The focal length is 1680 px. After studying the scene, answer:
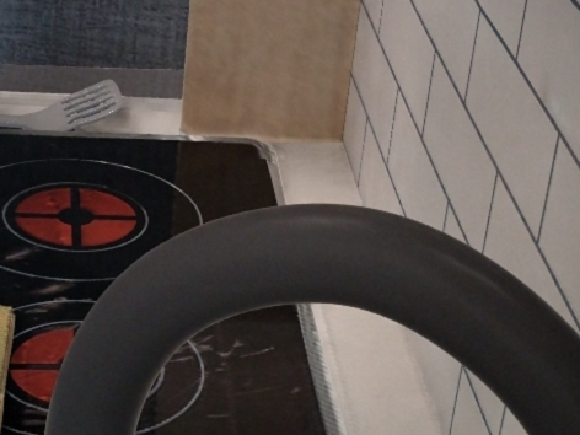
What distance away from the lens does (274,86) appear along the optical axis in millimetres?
787

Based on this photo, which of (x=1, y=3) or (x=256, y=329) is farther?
(x=1, y=3)

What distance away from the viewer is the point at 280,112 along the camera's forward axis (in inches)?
31.25

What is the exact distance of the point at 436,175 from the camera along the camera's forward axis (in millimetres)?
622

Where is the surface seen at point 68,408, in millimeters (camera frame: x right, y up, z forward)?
(-49, -42, 369)

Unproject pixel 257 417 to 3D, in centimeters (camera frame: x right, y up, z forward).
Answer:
(-1.2, -7.0, 59.3)

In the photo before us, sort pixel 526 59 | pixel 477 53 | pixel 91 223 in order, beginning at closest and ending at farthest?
pixel 526 59 → pixel 477 53 → pixel 91 223

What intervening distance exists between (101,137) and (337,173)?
0.111 m

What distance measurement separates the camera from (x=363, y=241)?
0.329m

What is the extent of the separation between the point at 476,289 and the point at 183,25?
59.5 cm

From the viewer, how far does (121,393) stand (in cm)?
36.4

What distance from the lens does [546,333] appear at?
325mm

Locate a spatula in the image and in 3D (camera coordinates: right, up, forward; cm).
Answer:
(57, 118), at (-11.0, 4.7, 79.2)

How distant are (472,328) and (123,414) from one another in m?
0.087

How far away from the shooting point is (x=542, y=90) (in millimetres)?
499

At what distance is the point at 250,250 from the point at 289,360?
0.294 metres

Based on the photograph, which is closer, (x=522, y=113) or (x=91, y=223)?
(x=522, y=113)

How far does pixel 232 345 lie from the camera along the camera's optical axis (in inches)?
24.89
